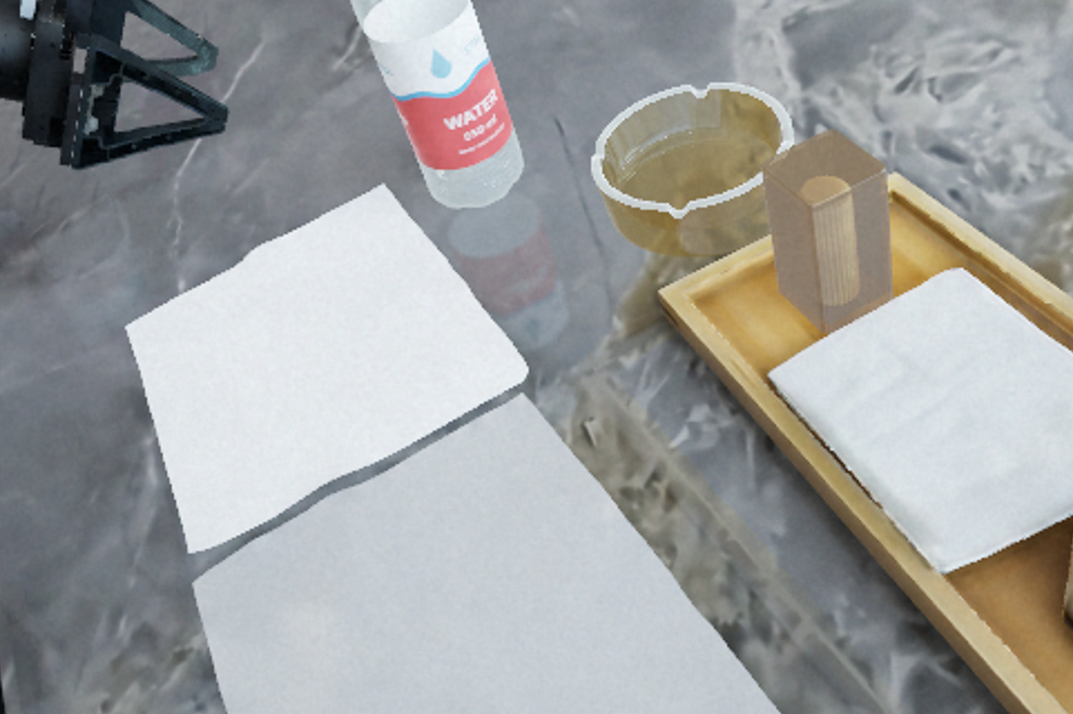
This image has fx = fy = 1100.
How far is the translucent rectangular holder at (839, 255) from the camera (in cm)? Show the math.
True size ~ 5.0 cm
Edge pixels: (774, 255), (889, 249)
Size in the image = sqrt((889 - 774)**2 + (255 - 249)**2) = 115 px
Distance = focal length * true size / size in the image = 1100 * 5.0 / 115 = 47.8 cm
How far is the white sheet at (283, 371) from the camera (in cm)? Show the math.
True size ~ 19.4 cm
Edge pixels: (158, 439), (461, 277)
Size in the image = sqrt((461 - 158)**2 + (439 - 277)**2) = 344 px
Distance = focal length * true size / size in the image = 1100 * 19.4 / 344 = 62.0 cm
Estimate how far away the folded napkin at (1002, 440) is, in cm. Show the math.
True size ~ 11.5 cm
Edge pixels: (883, 306), (1068, 515)
Size in the image = sqrt((1068 - 883)**2 + (515 - 306)**2) = 279 px
Distance = focal length * true size / size in the image = 1100 * 11.5 / 279 = 45.3 cm
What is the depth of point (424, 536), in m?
0.51
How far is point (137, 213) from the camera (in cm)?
80.5
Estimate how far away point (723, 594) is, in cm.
44.7
